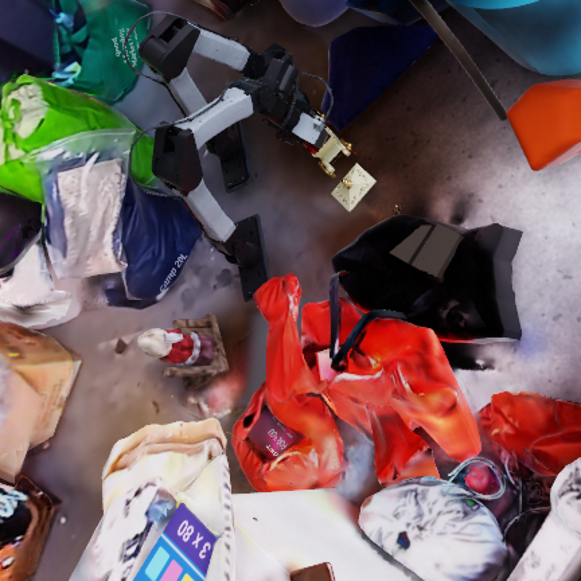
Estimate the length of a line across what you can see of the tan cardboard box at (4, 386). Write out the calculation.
True span ≈ 45.3 cm
Opposite edges: (4, 321), (4, 480)
Span in the image = 480 - 321 = 159 px
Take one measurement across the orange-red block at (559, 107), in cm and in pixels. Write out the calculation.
True span ≈ 16.3 cm
Opposite edges: (548, 82), (580, 152)
Span in the image = √((580 - 548)² + (152 - 82)²) = 77 px
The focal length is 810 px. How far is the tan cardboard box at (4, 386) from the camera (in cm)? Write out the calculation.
Distance = focal length · true span / span in the image = 810 · 45.3 / 159 = 230.8 cm
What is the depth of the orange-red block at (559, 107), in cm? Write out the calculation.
Distance = focal length · true span / span in the image = 810 · 16.3 / 77 = 171.5 cm
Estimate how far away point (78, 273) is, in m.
1.970
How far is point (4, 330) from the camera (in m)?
2.339
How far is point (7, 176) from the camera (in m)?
2.093
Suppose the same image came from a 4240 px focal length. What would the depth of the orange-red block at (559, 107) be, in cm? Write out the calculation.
Distance = focal length · true span / span in the image = 4240 · 16.3 / 77 = 897.6 cm
